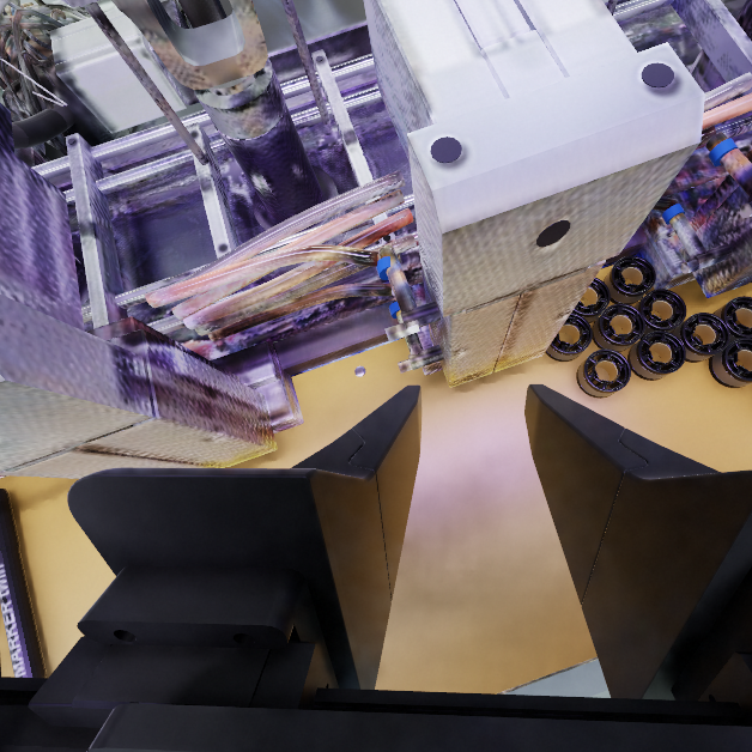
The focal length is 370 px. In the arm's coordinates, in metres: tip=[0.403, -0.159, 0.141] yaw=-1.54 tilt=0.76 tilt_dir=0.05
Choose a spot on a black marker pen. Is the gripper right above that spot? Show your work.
Black marker pen: at (5, 525)
Spot straight below the gripper: (460, 446)
Error right in the picture ≈ -0.264 m
Error up in the picture ≈ -0.048 m
Picture right, in the arm's axes = (cos(yaw), sin(yaw)) = (cos(-1.54), sin(-1.54)) = (0.031, -1.000)
Picture up, in the arm's axes = (-sin(yaw), cos(yaw)) = (1.000, 0.031)
Move = error right · picture right + error up · picture up = -0.264 · (0.031, -1.000) + (-0.048) · (1.000, 0.031) = (-0.056, 0.263) m
Target = tip + move = (0.403, -0.159) + (-0.056, 0.263) = (0.347, 0.104) m
Distance to move = √((-0.056)² + 0.263²) = 0.269 m
Lined up (within 0.02 m)? 0.269 ≥ 0.02, so no
